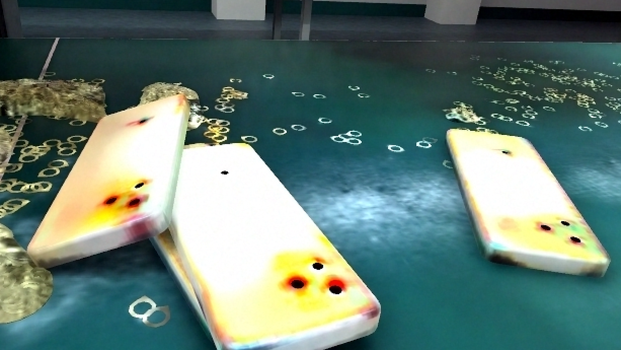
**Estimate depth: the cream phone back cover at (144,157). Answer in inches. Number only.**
8.2

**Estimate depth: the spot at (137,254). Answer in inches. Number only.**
7.3

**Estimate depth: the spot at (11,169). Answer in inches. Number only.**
8.9

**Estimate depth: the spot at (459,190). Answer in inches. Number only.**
9.9

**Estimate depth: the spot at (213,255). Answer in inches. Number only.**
6.4

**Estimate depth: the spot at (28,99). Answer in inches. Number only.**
11.3

